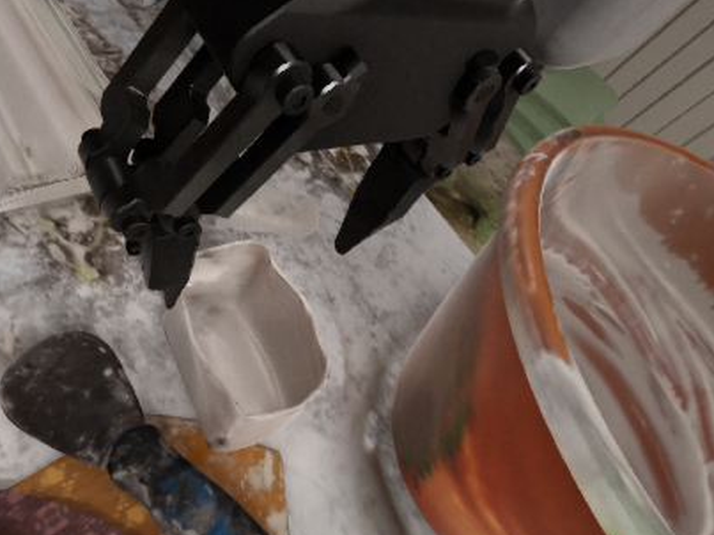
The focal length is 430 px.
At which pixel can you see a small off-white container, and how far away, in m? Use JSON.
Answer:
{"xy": [245, 378], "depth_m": 0.268}

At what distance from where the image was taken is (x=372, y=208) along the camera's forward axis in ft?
0.607

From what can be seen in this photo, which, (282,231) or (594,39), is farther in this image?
(594,39)

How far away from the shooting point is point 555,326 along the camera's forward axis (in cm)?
15.1

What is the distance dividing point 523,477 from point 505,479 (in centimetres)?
1.3

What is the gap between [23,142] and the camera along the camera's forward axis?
9.64 inches

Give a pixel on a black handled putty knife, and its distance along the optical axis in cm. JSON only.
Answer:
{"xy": [59, 411], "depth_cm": 20.1}

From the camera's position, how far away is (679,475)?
1.073 feet

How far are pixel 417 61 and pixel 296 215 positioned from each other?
249 mm

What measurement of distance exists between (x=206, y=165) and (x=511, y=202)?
140 millimetres

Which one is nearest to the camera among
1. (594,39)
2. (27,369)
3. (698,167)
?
(27,369)

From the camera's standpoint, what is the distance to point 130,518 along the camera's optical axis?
204 millimetres

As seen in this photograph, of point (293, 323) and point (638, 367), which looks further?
point (638, 367)

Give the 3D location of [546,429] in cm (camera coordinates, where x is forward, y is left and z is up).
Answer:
(15.9, -6.1, -5.7)

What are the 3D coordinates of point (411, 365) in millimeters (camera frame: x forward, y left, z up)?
(287, -29, -66)

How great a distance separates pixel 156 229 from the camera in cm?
10.2

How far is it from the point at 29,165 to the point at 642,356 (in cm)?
45.2

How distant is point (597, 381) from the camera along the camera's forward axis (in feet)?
1.236

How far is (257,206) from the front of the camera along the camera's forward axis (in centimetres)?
32.4
